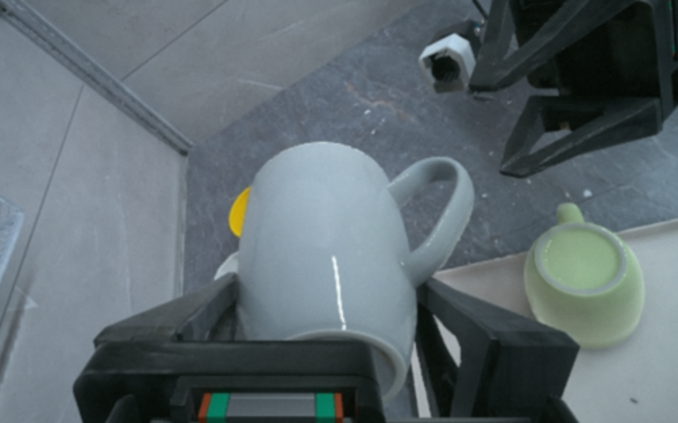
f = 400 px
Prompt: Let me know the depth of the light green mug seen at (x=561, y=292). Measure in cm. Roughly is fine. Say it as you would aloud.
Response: Thirty centimetres.

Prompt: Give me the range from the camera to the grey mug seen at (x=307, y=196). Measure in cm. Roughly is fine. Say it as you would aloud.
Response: Sixteen centimetres.

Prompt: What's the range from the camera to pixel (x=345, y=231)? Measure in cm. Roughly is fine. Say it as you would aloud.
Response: Fifteen centimetres.

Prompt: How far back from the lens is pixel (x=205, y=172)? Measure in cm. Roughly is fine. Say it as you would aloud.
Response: Seventy-seven centimetres.

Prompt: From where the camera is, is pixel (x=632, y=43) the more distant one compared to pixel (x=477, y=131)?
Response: No.

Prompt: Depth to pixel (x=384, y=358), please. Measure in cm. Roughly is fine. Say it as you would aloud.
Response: Fourteen centimetres.

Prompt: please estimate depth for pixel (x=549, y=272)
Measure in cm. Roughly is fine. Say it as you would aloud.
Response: Thirty-one centimetres.

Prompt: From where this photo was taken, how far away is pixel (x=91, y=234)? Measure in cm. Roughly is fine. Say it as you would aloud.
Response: Fifty-seven centimetres.

